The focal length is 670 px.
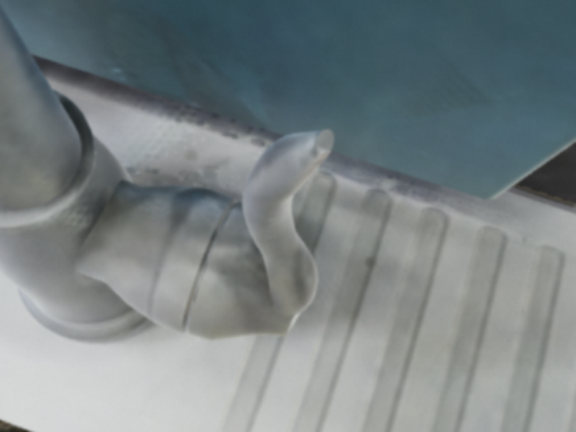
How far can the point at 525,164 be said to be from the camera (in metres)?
0.14

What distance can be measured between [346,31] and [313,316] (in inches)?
4.15

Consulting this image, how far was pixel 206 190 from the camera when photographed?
0.489 feet

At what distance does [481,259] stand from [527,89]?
105 mm

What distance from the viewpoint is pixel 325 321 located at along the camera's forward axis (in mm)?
197

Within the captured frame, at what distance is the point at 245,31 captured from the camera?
4.76 inches

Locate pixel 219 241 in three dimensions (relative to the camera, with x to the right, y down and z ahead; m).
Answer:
(-0.014, 0.005, 0.138)

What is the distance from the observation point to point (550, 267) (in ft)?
0.68

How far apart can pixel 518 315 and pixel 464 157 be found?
0.258 ft

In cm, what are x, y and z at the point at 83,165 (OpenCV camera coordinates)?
(-3.9, -1.0, 12.9)

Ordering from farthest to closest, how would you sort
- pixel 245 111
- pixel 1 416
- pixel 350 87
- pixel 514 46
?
pixel 1 416, pixel 245 111, pixel 350 87, pixel 514 46

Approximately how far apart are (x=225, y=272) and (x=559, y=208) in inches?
4.91

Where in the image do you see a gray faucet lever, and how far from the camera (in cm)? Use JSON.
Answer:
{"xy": [161, 243], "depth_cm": 13.8}

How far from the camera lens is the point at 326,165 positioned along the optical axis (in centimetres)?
21.4

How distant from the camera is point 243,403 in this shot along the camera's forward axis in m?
0.19

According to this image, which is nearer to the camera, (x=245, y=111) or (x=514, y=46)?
(x=514, y=46)

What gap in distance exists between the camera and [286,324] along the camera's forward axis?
0.14 m

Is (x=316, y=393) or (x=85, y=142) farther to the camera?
(x=316, y=393)
